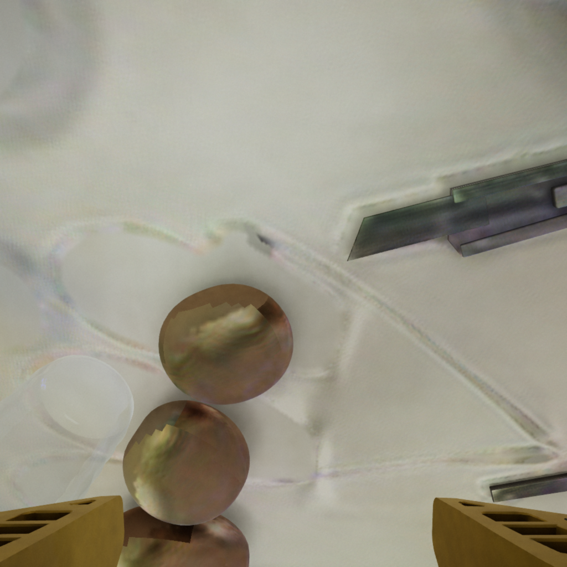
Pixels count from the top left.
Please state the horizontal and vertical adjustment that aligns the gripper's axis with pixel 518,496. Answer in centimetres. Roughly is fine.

To center pixel 518,496 on the tool axis, the gripper moves 12cm right and 5cm down.

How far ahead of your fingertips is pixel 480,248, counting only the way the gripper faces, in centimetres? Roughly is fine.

Looks like 8cm.

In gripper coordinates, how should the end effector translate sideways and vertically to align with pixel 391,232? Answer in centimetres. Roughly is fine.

To line the gripper up with pixel 391,232 in its own frame, it should move 5cm right and 8cm up.

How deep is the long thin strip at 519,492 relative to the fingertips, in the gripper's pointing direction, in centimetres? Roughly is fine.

Approximately 11cm.

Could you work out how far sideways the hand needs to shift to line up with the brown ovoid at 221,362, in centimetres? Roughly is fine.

2cm left to line up with the brown ovoid at 221,362.

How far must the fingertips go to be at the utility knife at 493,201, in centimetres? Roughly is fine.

That's about 15cm.

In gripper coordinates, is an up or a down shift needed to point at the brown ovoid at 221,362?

To aim directly at the brown ovoid at 221,362, the end effector must shift, in its own frame, up.

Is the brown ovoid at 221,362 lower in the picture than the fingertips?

No.

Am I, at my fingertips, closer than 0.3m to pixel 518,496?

yes

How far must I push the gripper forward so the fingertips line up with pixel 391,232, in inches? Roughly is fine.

It's 3in.

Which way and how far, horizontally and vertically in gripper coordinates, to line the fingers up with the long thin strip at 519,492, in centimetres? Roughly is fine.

The sideways and vertical offset from the gripper's axis to the long thin strip at 519,492 is 12cm right and 5cm down.

